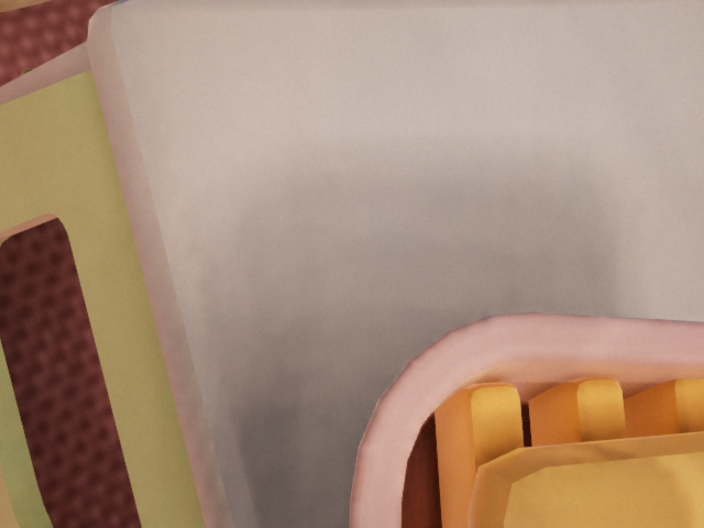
How much distance separates the camera from point (600, 15)? Give it in centimetres.
~20.7 centimeters

distance from camera to point (9, 497)? Give it in centimetres.
~25.7 centimeters

Looking at this photo, is point (614, 253) or point (205, 171) farther from where the picture was taken?
Point (614, 253)

How far off is point (66, 202) from whoever took this picture? Give it in centimetres.
~17.8 centimeters

If I'm looking through this camera, how far away is point (589, 361)? Give it in centimetres.
~8.7 centimeters

depth of point (256, 433)
Give it in centimetres.
~13.9 centimeters

Report the point-to-point distance between point (600, 15) and point (256, 433). Give it in centimetres.
~14.4 centimeters

